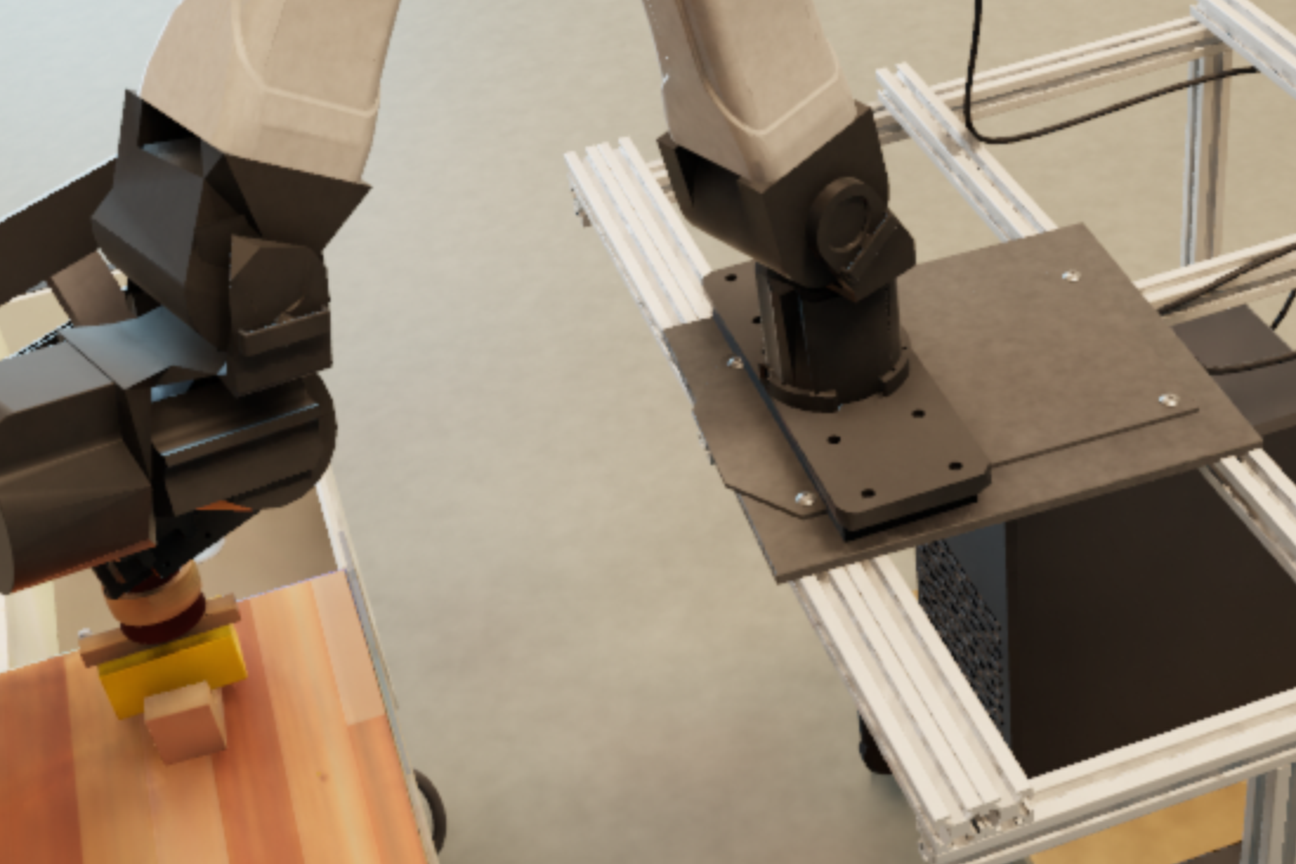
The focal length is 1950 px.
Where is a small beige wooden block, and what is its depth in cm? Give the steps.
Position in the image: (171, 718)
Endpoints: (151, 732), (223, 713)
Apparent span = sqrt((223 - 151)^2 + (732 - 713)^2) = 74 px
Real span: about 3.3 cm
Depth = focal length * real span / apparent span = 1950 * 3.3 / 74 = 87.0 cm
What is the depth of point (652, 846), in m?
1.494
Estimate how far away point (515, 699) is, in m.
1.631
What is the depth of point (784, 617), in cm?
167.2
